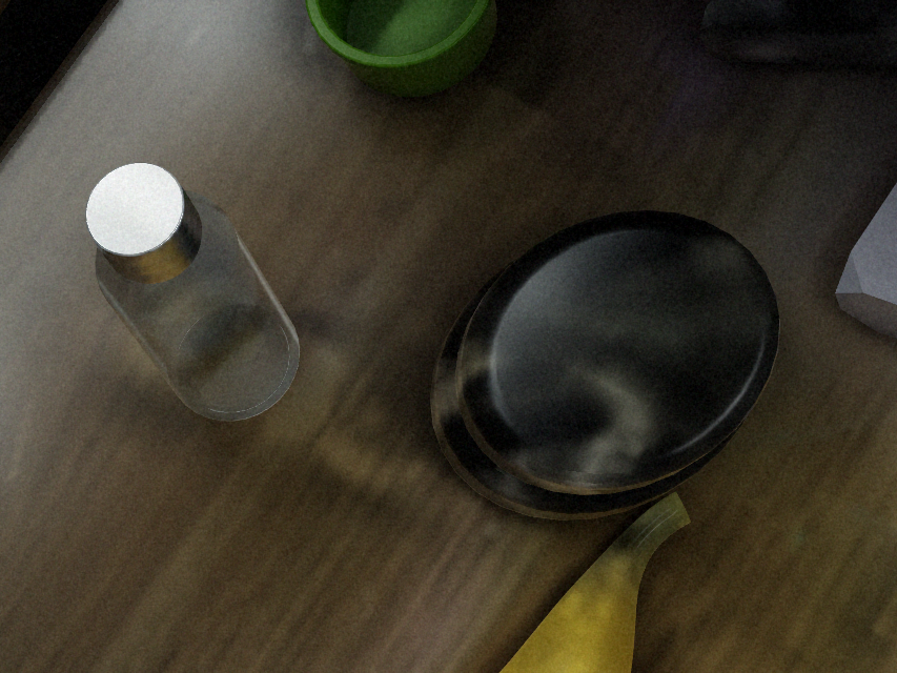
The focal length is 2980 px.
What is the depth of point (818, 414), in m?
0.714
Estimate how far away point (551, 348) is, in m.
0.679
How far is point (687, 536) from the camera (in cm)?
70.8
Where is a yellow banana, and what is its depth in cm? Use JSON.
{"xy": [573, 630], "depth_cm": 67.8}
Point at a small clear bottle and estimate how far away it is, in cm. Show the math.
Location: (179, 319)
Edges: (126, 328), (250, 253)
Apparent size = √((250 - 126)² + (328 - 253)²) = 145 px
Actual size ≈ 3.3 cm
Distance = focal length × actual size / apparent size = 2980 × 3.3 / 145 = 67.8 cm
